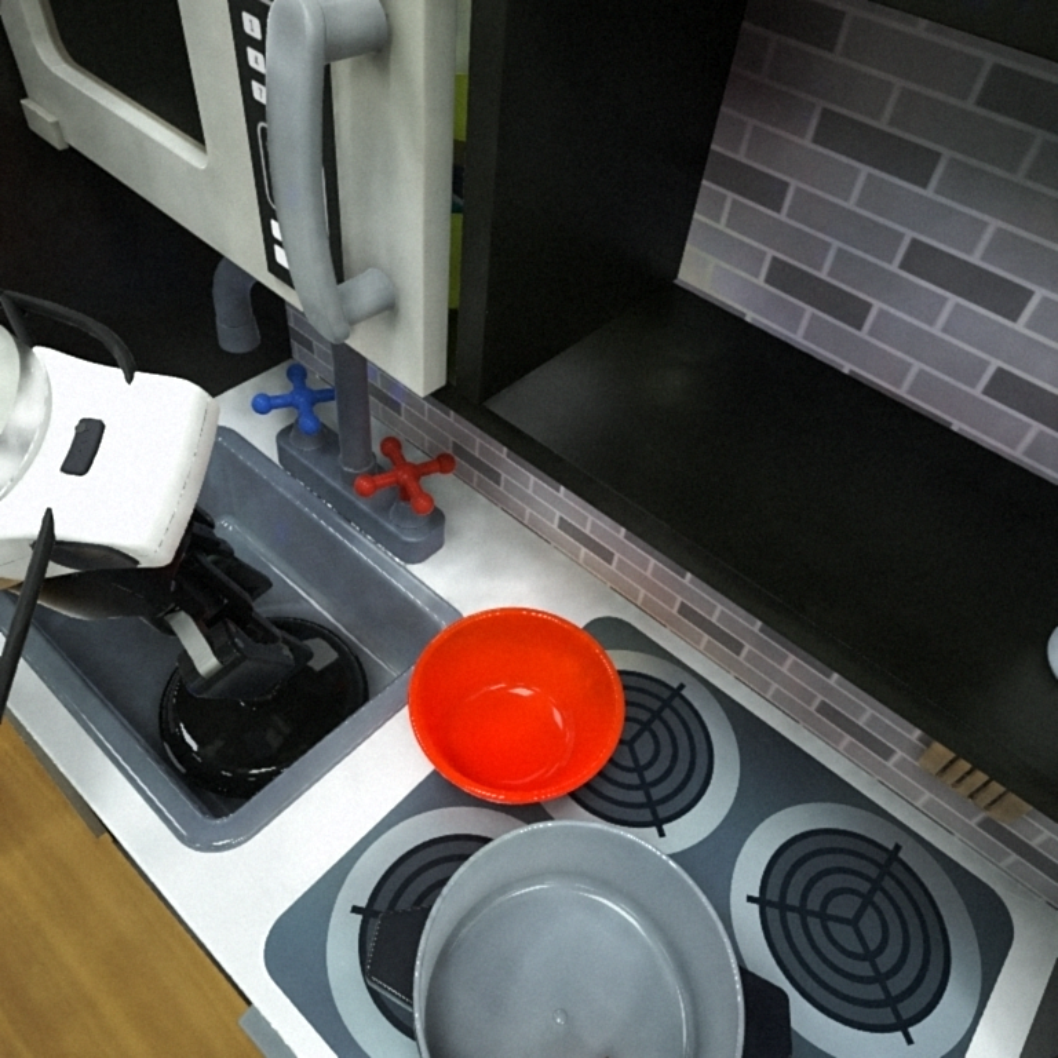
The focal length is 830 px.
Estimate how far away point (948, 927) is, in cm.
39.7
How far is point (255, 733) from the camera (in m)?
0.481
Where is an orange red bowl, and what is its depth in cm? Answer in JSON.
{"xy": [509, 700], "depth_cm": 45.1}
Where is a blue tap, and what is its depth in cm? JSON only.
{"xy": [299, 401], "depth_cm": 51.0}
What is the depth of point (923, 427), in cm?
30.9
